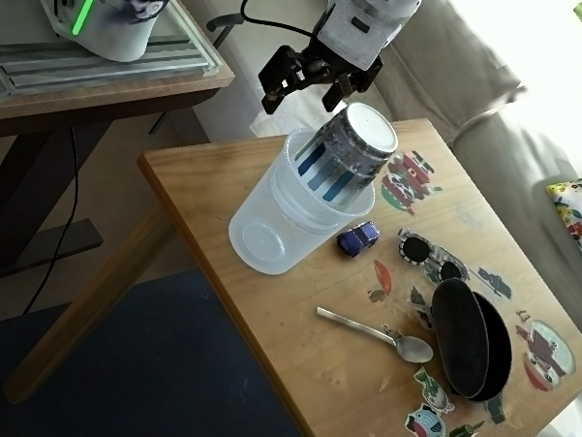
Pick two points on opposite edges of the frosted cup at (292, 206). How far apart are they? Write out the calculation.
Actual span ≈ 9.5 cm
Opposite edges: (262, 177), (327, 240)
Span in pixels = √((327 − 262)² + (240 − 177)²) = 91 px
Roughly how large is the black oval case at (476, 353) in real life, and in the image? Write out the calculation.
Actual span ≈ 15.7 cm
Opposite edges: (458, 278), (489, 401)
Span in pixels = √((489 − 458)² + (401 − 278)²) = 127 px
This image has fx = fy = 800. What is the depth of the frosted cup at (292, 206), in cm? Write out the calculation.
Distance = focal length × actual span ÷ span in pixels = 800 × 9.5 ÷ 91 = 83.5 cm
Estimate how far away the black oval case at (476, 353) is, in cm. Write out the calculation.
Distance = focal length × actual span ÷ span in pixels = 800 × 15.7 ÷ 127 = 98.9 cm
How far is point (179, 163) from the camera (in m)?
0.907
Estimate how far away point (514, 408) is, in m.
1.045
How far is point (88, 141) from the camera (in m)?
1.423
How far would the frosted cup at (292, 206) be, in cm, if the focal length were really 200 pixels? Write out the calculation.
Distance = focal length × actual span ÷ span in pixels = 200 × 9.5 ÷ 91 = 20.9 cm
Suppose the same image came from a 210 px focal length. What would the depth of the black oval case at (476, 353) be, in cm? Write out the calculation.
Distance = focal length × actual span ÷ span in pixels = 210 × 15.7 ÷ 127 = 26.0 cm
